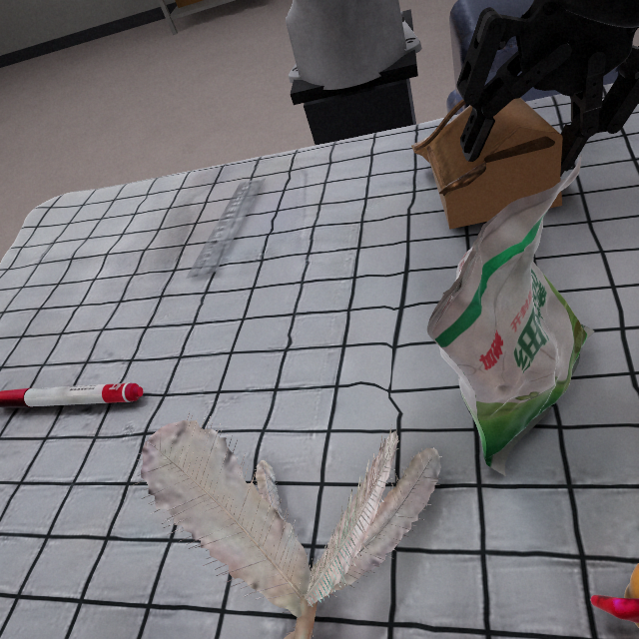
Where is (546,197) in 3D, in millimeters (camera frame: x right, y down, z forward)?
(103, -55, 244)

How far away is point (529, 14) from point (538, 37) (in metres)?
0.02

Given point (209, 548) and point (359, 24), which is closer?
point (209, 548)

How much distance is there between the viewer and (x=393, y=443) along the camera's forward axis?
0.705 feet

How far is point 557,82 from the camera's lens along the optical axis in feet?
1.30

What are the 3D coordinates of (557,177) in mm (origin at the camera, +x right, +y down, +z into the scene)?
(192, -115, 436)

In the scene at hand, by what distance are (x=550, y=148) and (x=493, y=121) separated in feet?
0.16

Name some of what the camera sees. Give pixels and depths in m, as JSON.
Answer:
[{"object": "clear ruler", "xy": [235, 211], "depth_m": 0.584}]

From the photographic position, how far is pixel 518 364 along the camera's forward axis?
258 mm

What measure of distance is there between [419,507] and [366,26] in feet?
1.97

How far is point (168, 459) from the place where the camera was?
0.25 metres

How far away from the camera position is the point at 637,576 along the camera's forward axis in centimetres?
23.2

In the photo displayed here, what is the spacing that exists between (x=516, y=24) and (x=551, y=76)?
0.05m

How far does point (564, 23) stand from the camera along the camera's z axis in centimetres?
36.8

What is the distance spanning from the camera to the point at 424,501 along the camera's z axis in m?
0.30

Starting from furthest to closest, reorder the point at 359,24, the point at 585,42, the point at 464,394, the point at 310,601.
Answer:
the point at 359,24
the point at 585,42
the point at 464,394
the point at 310,601

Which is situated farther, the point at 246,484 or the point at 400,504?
the point at 400,504

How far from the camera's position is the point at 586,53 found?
0.38 m
